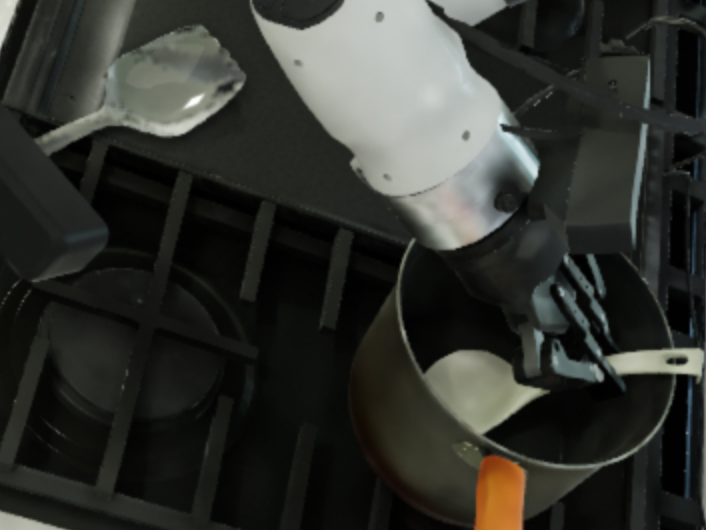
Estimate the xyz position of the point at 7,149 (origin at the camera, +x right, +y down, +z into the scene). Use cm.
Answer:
(-14.8, -4.9, 70.9)

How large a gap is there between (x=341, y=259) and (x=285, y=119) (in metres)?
0.123

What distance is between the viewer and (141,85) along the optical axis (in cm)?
114.7

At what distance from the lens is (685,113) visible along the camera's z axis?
1370mm

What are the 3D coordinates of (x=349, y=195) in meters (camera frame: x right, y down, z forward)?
(-0.002, -0.050, 1.166)

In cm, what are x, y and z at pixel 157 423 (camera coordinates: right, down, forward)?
(-12.6, 10.2, 104.7)

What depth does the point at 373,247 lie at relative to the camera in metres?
1.157

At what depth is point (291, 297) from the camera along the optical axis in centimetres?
115.8

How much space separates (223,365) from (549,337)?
233 mm

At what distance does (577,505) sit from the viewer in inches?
45.19

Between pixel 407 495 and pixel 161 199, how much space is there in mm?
272

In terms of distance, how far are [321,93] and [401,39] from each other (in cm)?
5.0

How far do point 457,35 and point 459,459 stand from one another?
0.846 ft

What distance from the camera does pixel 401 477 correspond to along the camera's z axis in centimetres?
101.1

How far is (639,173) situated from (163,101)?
0.396 metres

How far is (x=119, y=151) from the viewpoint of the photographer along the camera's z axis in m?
1.114

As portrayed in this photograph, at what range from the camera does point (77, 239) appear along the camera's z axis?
70.1 cm

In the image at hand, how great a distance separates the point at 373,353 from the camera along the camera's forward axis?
101.0 centimetres
